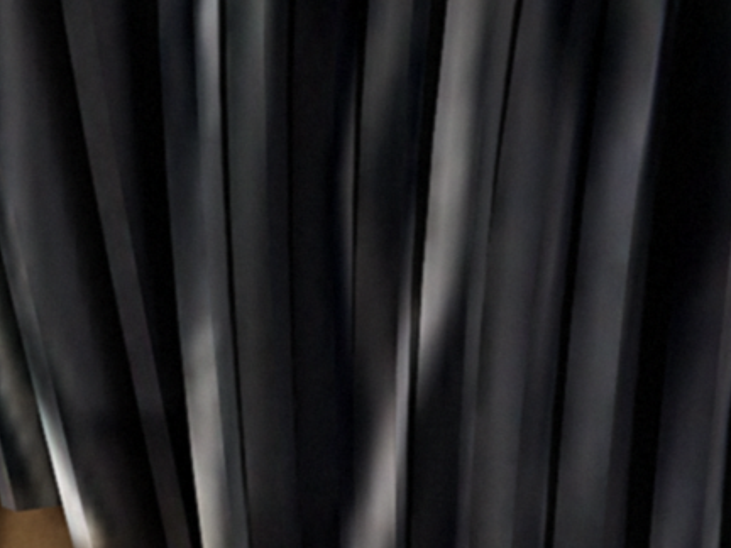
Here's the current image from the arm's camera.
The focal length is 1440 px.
### Looking at this photo, what's the depth of the surface at (83, 251)? Tell me briefly.
Estimated at 10.7 centimetres.

### Looking at this photo, what's the depth of the surface at (486, 454)? Tell me briefly.
Estimated at 9.4 centimetres.

### Looking at this photo, what's the depth of the surface at (406, 14)? Tell me briefly.
Estimated at 9.3 centimetres.

### Looking at this photo, what's the depth of the surface at (699, 449)? Tell me briefly.
Estimated at 9.3 centimetres.

### Looking at this photo, what's the depth of the surface at (655, 496)? Tell me briefly.
Estimated at 9.5 centimetres.

### Looking at this photo, what's the depth of the surface at (704, 105)? Tell me briefly.
Estimated at 9.1 centimetres.

